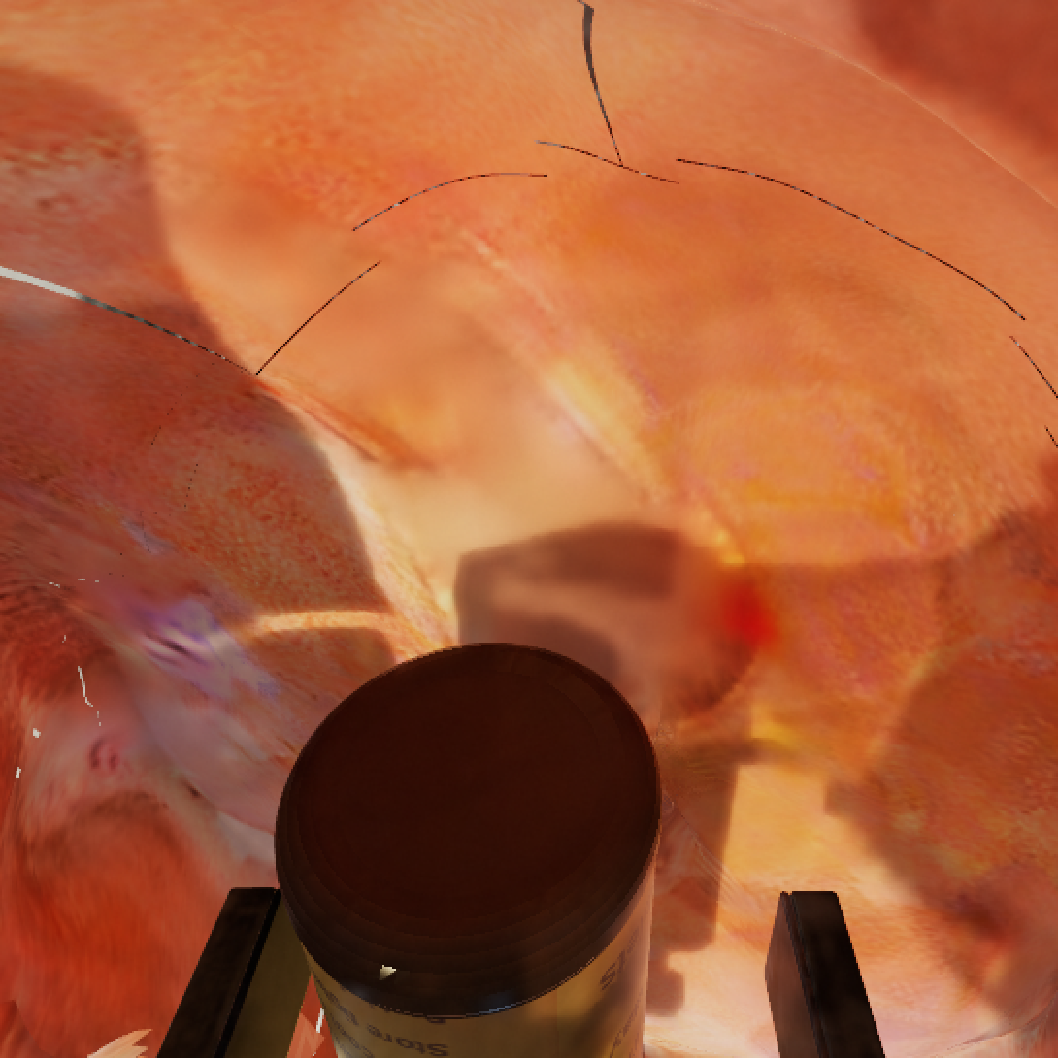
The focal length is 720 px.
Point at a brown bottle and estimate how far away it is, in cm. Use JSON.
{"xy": [544, 800], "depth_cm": 8.9}
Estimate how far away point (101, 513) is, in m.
0.12
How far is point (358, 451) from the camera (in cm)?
11.7
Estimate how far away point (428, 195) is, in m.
0.09
